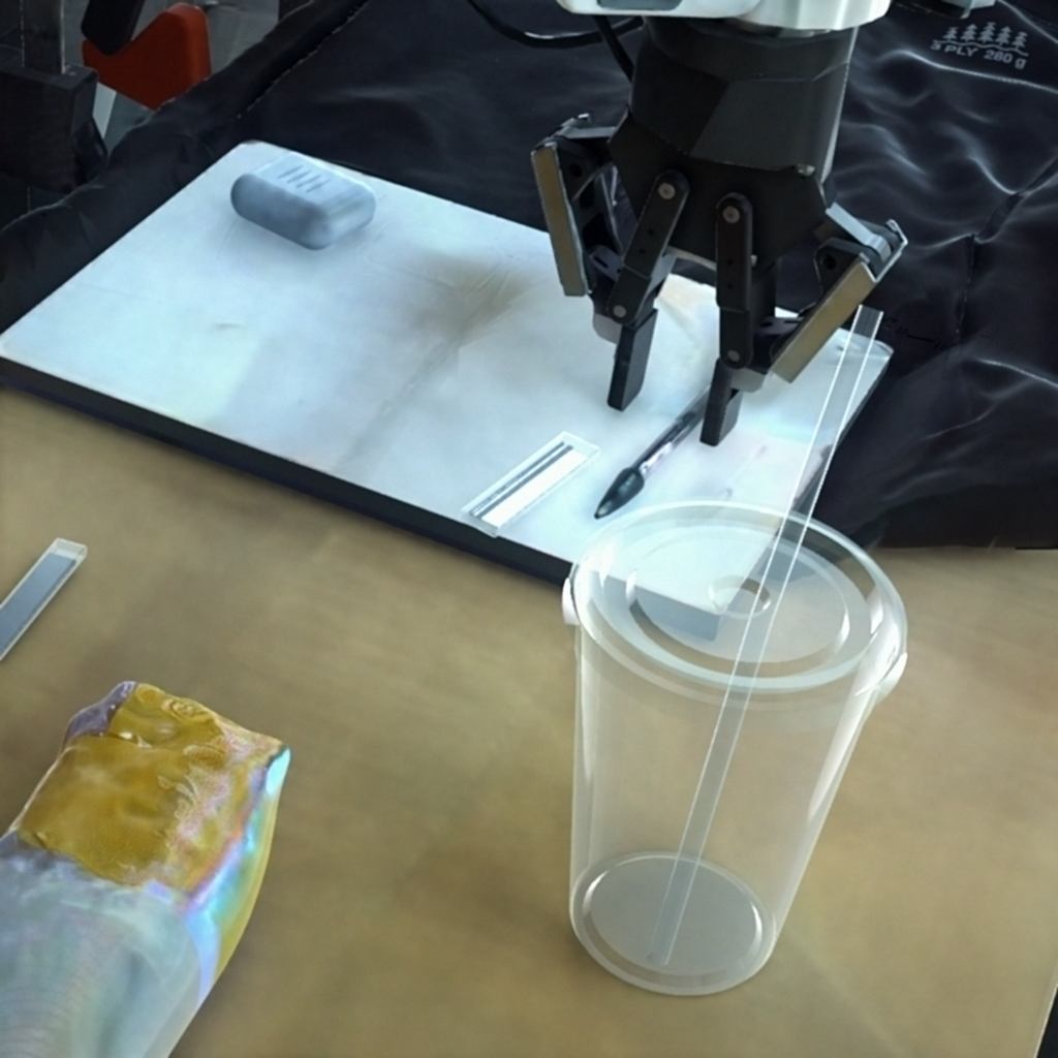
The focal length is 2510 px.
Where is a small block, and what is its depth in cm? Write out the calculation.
Position in the image: (311, 211)
Edges: (243, 173), (362, 228)
Size in the image = sqrt((362 - 243)^2 + (228 - 173)^2) = 131 px
Real size: about 5.3 cm
Distance from the camera = focal length * real size / size in the image = 2510 * 5.3 / 131 = 101.5 cm
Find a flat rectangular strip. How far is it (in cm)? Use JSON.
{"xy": [539, 477], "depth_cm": 90.7}
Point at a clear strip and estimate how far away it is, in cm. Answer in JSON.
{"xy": [867, 317], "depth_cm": 67.3}
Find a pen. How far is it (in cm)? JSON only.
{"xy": [626, 483], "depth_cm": 90.3}
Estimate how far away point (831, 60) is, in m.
0.835
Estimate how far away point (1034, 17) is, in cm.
128.0
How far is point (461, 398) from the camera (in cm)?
95.0
